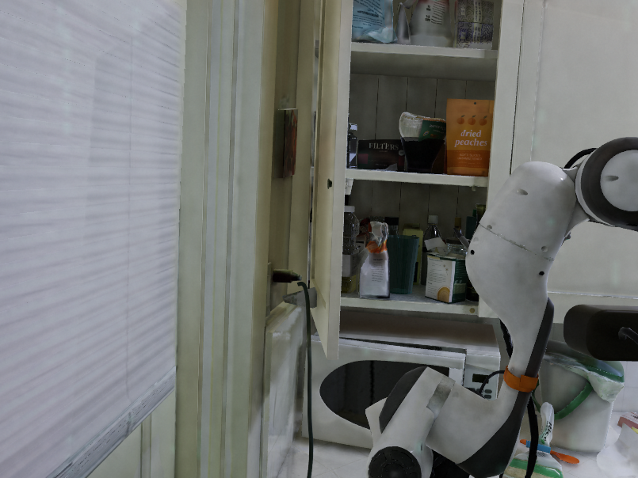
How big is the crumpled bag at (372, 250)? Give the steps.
Real size ~ 18.9 cm
Edge pixels: (372, 221), (372, 298)
Size in pixels = 298 - 221 = 77 px
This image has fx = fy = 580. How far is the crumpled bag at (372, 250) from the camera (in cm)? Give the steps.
Distance = focal length * real size / size in pixels = 580 * 18.9 / 77 = 142.4 cm
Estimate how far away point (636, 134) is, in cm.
128.2
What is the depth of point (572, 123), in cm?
129.0
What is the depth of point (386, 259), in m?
1.369
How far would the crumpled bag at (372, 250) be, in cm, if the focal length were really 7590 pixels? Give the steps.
Distance = focal length * real size / size in pixels = 7590 * 18.9 / 77 = 1863.0 cm
